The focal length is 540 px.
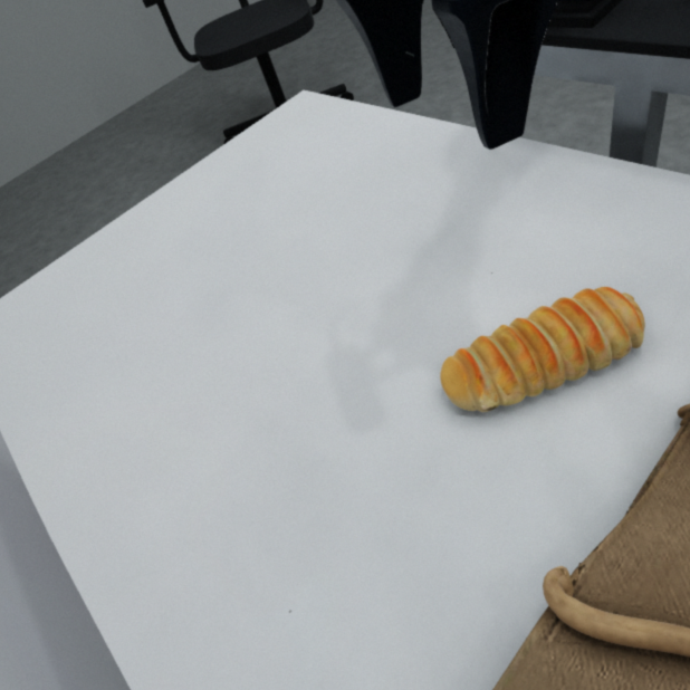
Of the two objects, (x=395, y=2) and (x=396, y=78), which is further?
(x=396, y=78)

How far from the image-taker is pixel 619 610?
265 mm

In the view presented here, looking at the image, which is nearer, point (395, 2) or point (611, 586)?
point (611, 586)

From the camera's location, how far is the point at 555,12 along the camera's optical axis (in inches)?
23.11

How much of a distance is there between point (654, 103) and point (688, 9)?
83mm

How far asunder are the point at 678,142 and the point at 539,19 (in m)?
1.839

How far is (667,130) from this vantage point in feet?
5.805

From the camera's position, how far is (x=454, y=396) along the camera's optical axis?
0.408 metres

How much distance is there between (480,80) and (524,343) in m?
0.207

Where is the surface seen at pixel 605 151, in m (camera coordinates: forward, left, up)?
(1.789, -0.868, 0.640)

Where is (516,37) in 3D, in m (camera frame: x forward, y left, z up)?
(0.250, -0.079, 0.140)

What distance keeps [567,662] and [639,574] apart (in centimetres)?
6.0

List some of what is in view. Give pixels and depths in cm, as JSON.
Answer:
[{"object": "long bread", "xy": [557, 339], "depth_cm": 39.7}]

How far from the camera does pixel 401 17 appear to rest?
0.333m

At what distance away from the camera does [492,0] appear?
22.1 cm

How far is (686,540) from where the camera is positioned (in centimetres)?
28.2

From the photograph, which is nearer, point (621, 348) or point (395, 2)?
point (395, 2)

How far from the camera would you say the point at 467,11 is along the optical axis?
22.1cm
